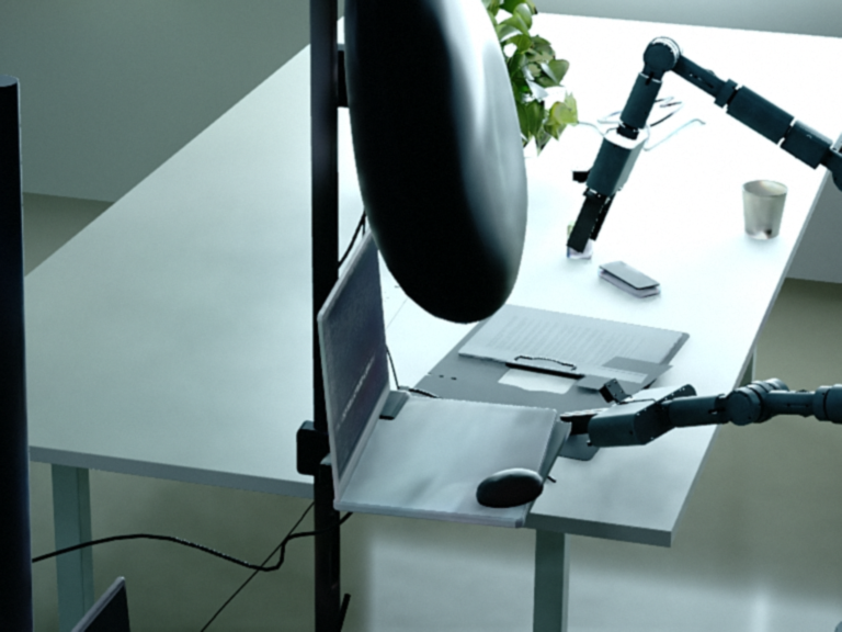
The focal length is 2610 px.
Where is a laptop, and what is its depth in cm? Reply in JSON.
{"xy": [479, 443], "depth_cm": 345.7}
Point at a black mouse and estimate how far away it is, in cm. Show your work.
Pixel: (504, 496)
Endpoints: (477, 488), (543, 488)
Apparent span = 543 − 477 = 66 px
True span ≈ 8.6 cm
Depth = focal length × true span / apparent span = 2610 × 8.6 / 66 = 340.1 cm
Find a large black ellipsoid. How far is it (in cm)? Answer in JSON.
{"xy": [457, 185], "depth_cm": 308.4}
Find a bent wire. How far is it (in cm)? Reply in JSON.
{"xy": [670, 99], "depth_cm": 520.8}
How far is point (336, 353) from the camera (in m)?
3.268
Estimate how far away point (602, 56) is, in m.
5.498
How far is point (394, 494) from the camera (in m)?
3.307
